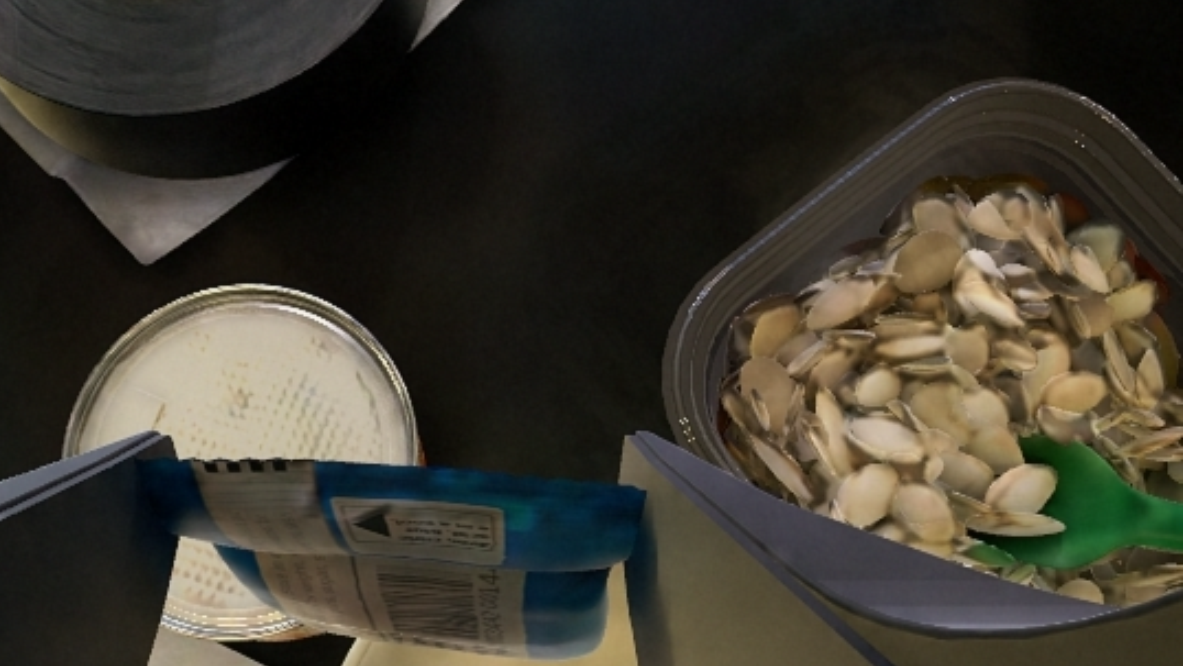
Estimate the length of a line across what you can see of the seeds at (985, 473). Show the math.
Real size ≈ 2.7 cm
Endpoints: (978, 531), (993, 422)
Apparent size = √((993 - 978)² + (531 - 422)²) = 110 px
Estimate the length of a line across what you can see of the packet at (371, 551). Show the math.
Real size ≈ 4.7 cm
Endpoints: (167, 531), (608, 575)
Apparent size = √((608 - 167)² + (575 - 531)²) = 443 px
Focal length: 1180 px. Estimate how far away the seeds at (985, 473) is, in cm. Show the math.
Depth = focal length · real size / apparent size = 1180 · 2.7 / 110 = 29.0 cm
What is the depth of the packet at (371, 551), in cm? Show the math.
Depth = focal length · real size / apparent size = 1180 · 4.7 / 443 = 12.5 cm
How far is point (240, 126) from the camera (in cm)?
34.2
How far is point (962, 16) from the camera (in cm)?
38.8
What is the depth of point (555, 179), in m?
0.372
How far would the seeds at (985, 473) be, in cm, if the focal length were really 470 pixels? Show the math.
Depth = focal length · real size / apparent size = 470 · 2.7 / 110 = 11.5 cm
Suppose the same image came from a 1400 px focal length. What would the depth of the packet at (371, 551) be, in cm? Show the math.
Depth = focal length · real size / apparent size = 1400 · 4.7 / 443 = 14.9 cm
